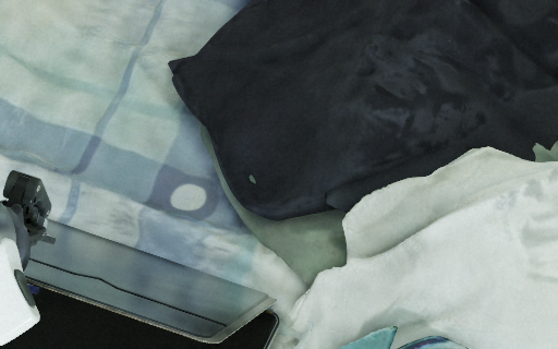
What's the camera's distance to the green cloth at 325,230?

1.81m

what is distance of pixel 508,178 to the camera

1.76m

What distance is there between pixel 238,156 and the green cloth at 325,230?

0.12m

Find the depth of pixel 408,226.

1.77m

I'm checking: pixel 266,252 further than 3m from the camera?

no

